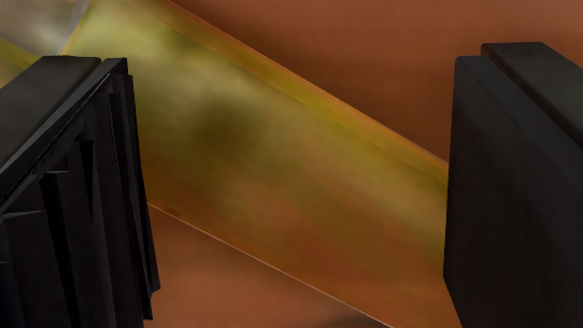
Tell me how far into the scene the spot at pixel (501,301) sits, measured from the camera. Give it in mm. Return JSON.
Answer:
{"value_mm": 62}
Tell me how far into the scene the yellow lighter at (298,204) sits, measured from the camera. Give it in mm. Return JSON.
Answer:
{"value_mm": 82}
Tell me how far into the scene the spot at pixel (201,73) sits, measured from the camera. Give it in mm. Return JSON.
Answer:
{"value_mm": 76}
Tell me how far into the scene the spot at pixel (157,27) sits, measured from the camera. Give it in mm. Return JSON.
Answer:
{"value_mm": 74}
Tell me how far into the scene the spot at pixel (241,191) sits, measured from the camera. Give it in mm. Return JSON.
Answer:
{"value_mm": 81}
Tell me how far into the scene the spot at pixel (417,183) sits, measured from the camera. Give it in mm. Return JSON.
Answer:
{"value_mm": 81}
